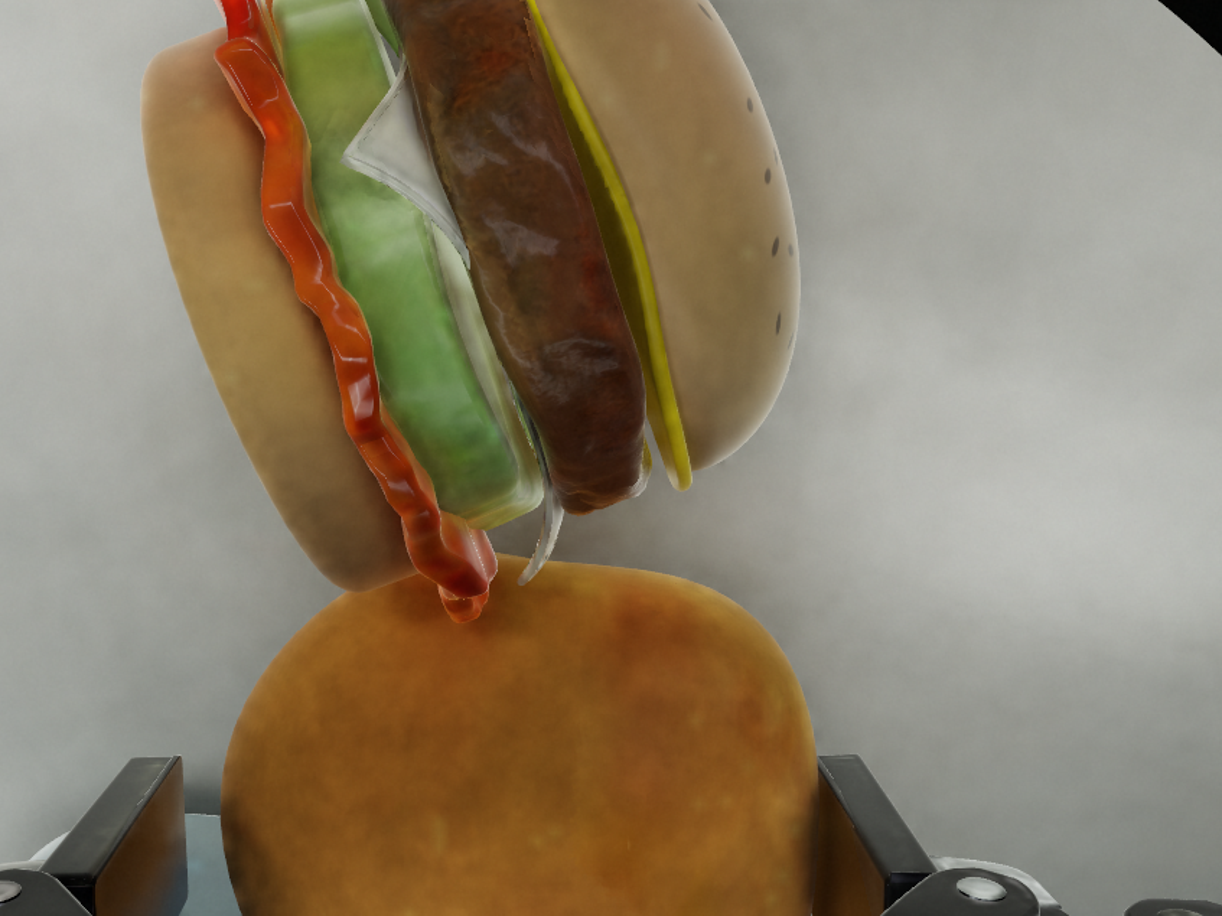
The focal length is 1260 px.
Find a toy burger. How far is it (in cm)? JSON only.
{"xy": [377, 367], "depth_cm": 11.8}
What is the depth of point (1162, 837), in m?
0.221
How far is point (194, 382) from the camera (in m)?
0.209
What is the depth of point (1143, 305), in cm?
17.8
